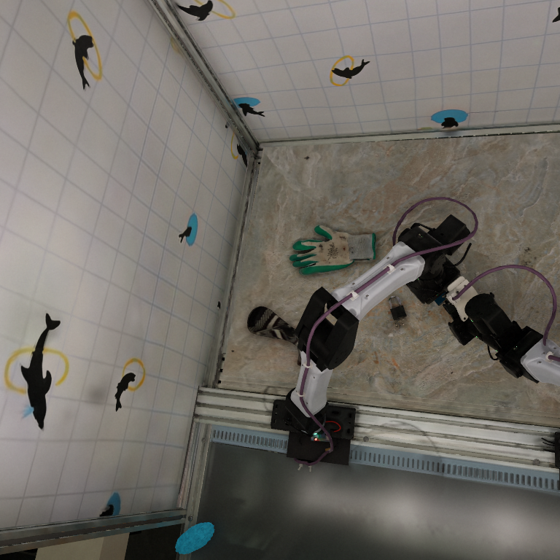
Question: Judging by depth only, is point 14,102 nearer to the viewer than the blue scouring ball @ 205,533?
Answer: yes

Question: What is the depth value of the black striped sock @ 272,324?
Answer: approximately 4.5ft

Question: Say which is nearer to the lens: point 529,449 or the work glove @ 341,242.
Answer: point 529,449

Question: What distance is there between the work glove @ 341,242 and the black striped sock @ 272,324?
Answer: approximately 0.9ft

Question: quick check: point 5,440 or point 380,149 closer to cam?
Answer: point 5,440

